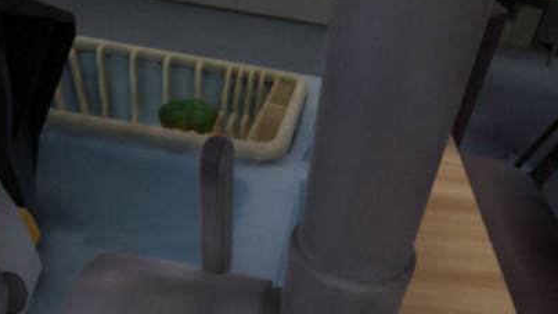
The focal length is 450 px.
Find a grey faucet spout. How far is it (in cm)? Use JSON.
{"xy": [410, 83], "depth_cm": 5.2}
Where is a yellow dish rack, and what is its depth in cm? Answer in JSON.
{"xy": [288, 89], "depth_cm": 33.7}
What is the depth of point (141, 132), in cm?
23.2
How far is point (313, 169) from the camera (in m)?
0.07
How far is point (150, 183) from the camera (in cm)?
23.7
